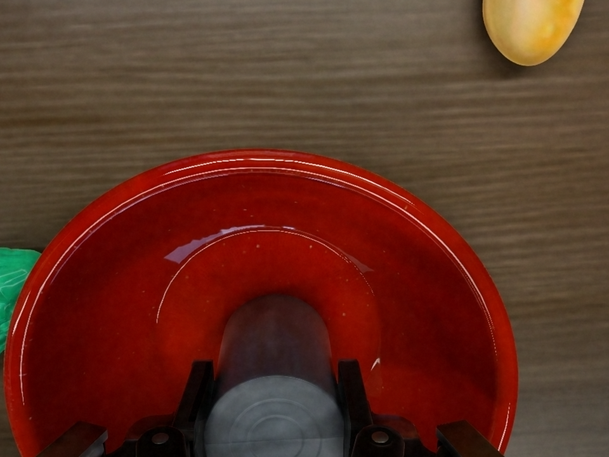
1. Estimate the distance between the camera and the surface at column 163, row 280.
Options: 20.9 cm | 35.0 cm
20.9 cm
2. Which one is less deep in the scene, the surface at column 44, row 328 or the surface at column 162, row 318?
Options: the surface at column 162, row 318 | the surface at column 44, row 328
the surface at column 44, row 328
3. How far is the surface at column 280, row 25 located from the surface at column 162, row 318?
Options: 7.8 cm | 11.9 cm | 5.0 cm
11.9 cm
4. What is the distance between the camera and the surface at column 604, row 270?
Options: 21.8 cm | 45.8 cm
21.8 cm
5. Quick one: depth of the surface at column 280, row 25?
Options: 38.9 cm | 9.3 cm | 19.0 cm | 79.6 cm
19.0 cm
